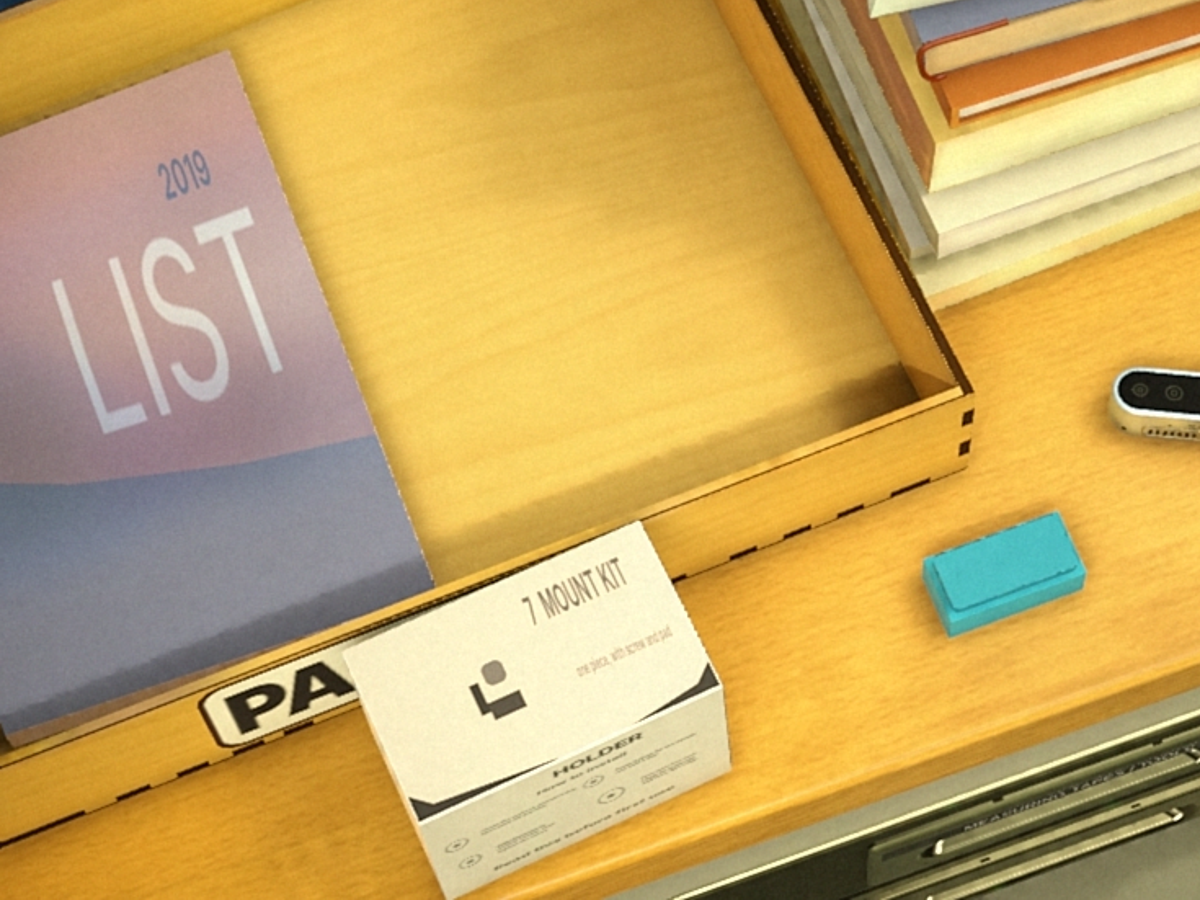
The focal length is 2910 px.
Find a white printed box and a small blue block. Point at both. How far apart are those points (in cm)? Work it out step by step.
White printed box: pixel (511, 735), depth ≈ 114.7 cm
Small blue block: pixel (998, 585), depth ≈ 125.1 cm
Difference in the image plane ≈ 20.4 cm
Depth difference = 125.1 − 114.7 = 10.4 cm
Distance = √(difference in the image plane² + depth difference²) = √(20.4² + 10.4²) = 22.9 cm
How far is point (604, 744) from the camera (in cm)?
114.9
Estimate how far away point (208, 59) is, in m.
1.372
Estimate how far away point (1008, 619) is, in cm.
127.0
